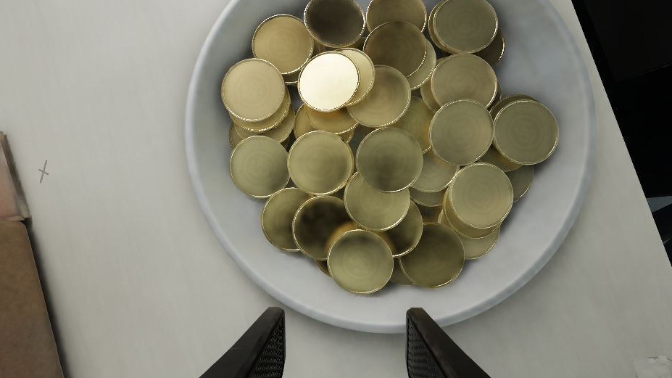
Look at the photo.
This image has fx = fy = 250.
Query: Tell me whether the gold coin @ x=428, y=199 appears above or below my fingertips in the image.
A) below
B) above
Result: B
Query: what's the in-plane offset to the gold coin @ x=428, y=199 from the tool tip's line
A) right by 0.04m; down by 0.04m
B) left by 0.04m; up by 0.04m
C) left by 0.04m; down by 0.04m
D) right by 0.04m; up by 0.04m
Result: D
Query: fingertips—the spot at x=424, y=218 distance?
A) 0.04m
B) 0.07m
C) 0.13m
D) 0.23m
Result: B
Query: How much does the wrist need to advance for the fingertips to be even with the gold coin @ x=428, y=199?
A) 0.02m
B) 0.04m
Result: B
